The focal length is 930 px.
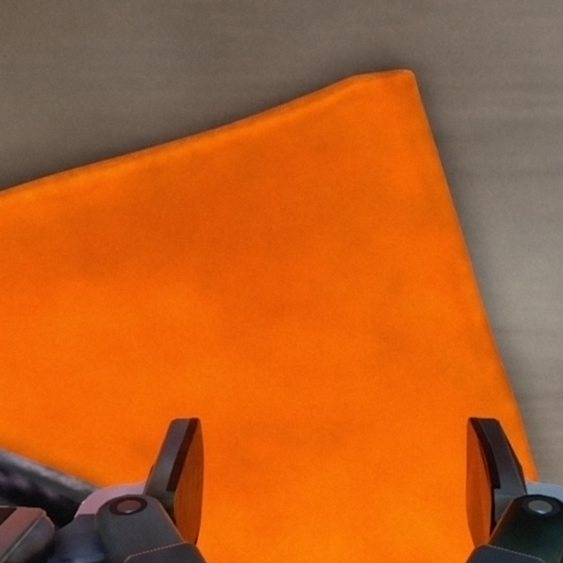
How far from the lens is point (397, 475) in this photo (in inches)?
10.06

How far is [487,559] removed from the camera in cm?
14.2

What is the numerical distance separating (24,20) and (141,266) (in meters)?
0.069

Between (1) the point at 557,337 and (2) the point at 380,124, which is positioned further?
(1) the point at 557,337

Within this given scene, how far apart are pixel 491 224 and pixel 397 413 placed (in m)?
0.057

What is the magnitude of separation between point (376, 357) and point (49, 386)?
8.8cm

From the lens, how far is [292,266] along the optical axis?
9.38 inches

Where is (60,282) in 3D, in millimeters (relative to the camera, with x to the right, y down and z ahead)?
(-56, 0, 241)

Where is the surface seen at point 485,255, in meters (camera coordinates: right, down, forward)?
(0.056, -0.007, 0.252)

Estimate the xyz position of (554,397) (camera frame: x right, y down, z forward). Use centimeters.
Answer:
(7.8, 3.3, 26.4)

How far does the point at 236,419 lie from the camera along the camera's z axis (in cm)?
25.1

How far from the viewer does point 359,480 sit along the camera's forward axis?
10.08 inches

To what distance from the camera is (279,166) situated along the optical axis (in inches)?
9.00

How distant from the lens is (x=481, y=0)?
0.763 ft

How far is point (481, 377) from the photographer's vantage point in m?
0.246

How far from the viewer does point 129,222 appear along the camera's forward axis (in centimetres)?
23.4

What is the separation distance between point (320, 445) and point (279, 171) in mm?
76

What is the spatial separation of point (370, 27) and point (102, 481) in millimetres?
141

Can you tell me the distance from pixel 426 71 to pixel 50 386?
0.130 metres

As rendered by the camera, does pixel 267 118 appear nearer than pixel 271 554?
Yes

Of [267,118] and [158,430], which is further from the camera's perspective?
[158,430]
